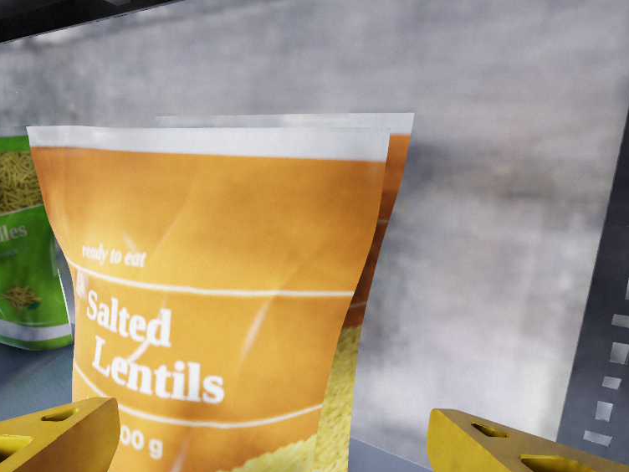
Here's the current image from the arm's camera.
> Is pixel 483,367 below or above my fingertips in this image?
Pixel 483,367 appears above the fingertips in the image.
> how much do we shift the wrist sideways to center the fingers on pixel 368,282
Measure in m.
It comes to 0.052 metres right.
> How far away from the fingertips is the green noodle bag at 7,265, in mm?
The green noodle bag at 7,265 is 391 millimetres away.
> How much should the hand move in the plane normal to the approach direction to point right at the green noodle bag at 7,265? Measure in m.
Go 0.297 metres left and 0.060 metres down.
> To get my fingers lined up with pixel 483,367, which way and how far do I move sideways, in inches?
That's 6.3 inches right.
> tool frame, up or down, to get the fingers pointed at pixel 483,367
Move the gripper down.
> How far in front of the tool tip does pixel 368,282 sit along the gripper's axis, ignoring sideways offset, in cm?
I'd say 9.8 centimetres.
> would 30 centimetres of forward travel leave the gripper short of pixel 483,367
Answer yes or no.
No.
